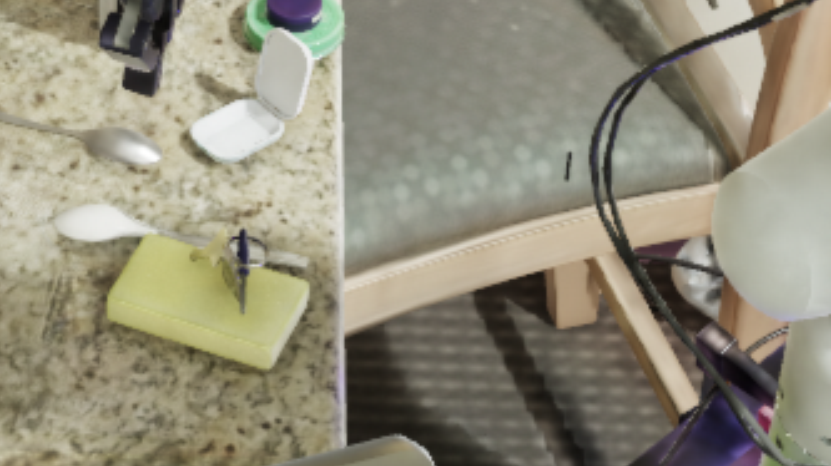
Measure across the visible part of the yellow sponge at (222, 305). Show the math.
Actual size ≈ 11.7 cm
Endpoints: (121, 274), (294, 328)
Size in the image = √((294 − 121)² + (328 − 274)²) = 181 px
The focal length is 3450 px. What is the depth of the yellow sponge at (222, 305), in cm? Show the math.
Distance from the camera = focal length × actual size / size in the image = 3450 × 11.7 / 181 = 223.0 cm
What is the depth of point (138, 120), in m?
2.370
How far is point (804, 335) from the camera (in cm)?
211.9
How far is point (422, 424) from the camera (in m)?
3.475
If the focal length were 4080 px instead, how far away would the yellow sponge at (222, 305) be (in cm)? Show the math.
Distance from the camera = focal length × actual size / size in the image = 4080 × 11.7 / 181 = 263.7 cm
